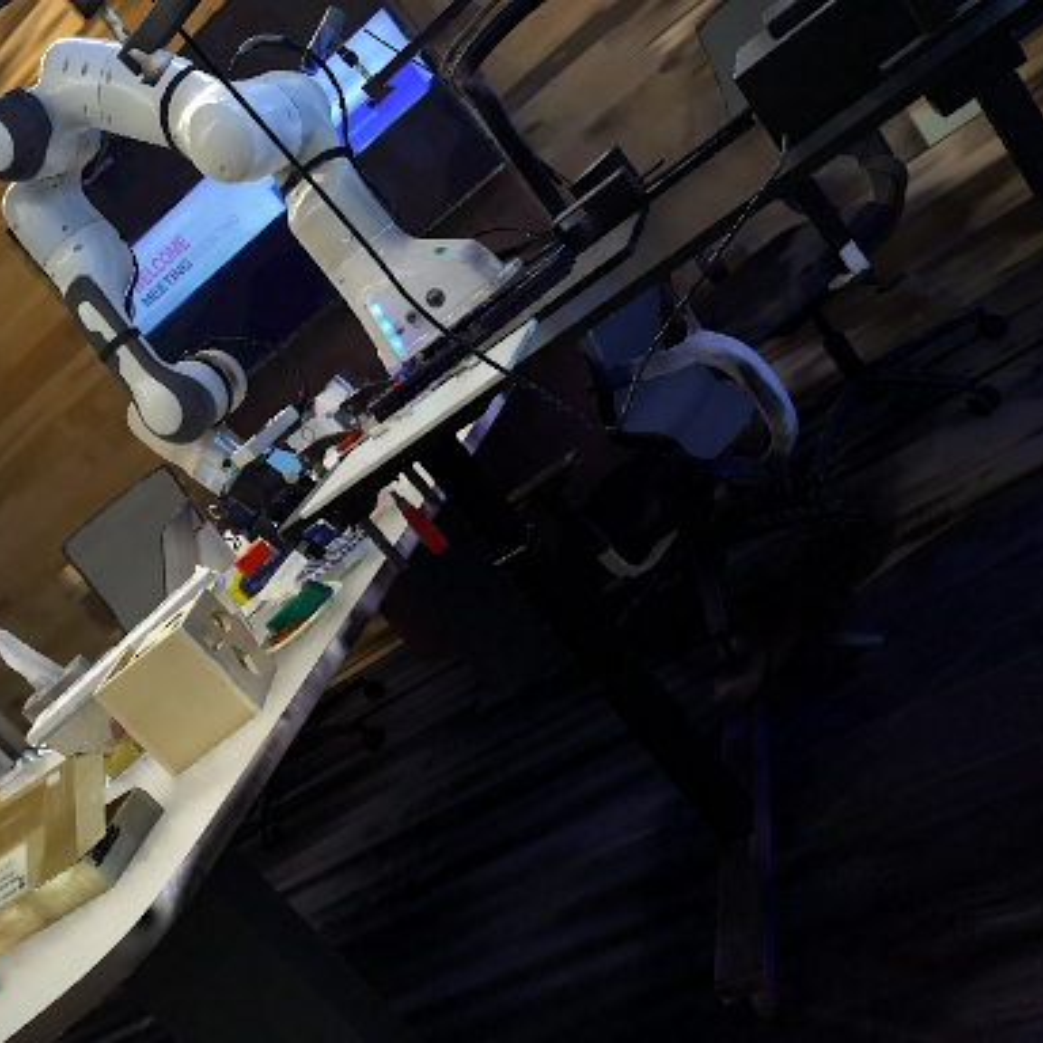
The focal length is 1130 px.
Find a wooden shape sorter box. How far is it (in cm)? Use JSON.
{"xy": [175, 726], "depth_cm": 133.3}
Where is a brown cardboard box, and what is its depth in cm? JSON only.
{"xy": [31, 843], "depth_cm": 120.4}
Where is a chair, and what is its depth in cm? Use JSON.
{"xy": [783, 302], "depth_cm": 237.3}
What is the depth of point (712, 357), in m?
2.204
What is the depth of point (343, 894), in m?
2.633
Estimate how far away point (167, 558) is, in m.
2.116
